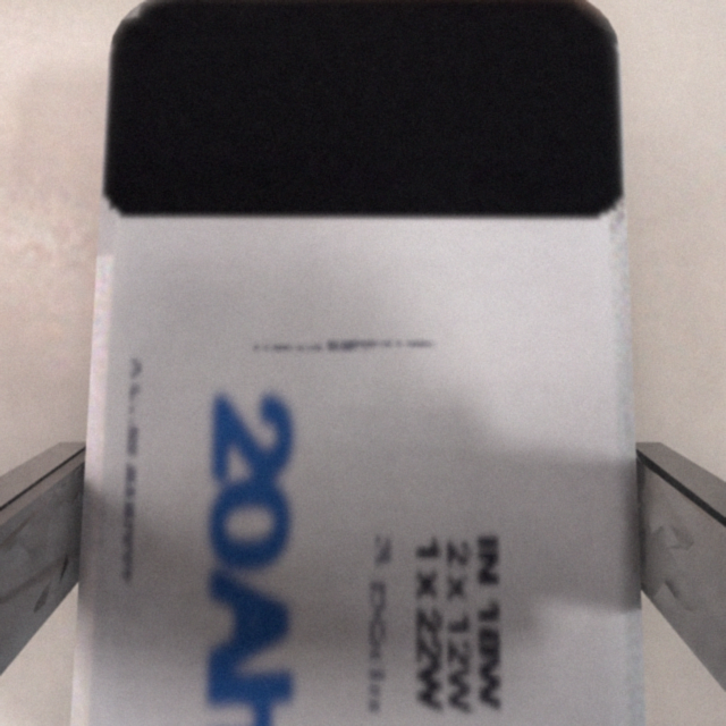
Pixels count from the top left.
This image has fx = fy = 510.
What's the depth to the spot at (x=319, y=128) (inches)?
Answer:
~2.6 inches
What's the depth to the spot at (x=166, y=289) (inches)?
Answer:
~2.5 inches
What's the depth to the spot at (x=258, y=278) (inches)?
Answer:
~2.5 inches
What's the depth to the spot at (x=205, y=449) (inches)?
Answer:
~2.4 inches
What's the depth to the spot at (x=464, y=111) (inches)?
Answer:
~2.5 inches
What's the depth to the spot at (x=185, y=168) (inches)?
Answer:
~2.5 inches
